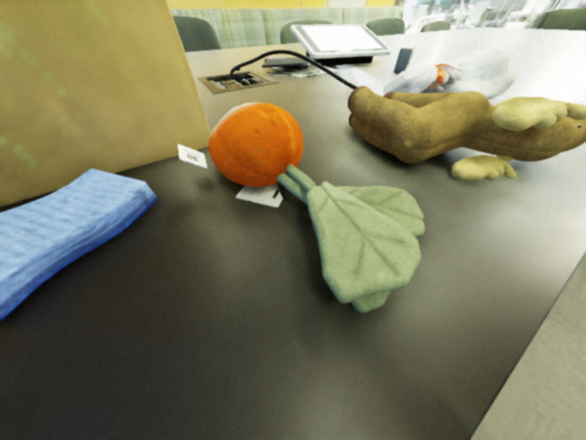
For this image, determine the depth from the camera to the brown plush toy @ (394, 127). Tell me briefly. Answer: Its depth is about 182 millimetres.
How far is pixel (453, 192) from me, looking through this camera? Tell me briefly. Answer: 172 millimetres, roughly.
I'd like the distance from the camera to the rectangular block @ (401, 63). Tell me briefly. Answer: 477 millimetres.
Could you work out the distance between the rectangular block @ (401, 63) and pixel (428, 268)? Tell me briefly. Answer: ~598 millimetres
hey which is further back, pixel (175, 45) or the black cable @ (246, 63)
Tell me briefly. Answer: It would be the black cable @ (246, 63).
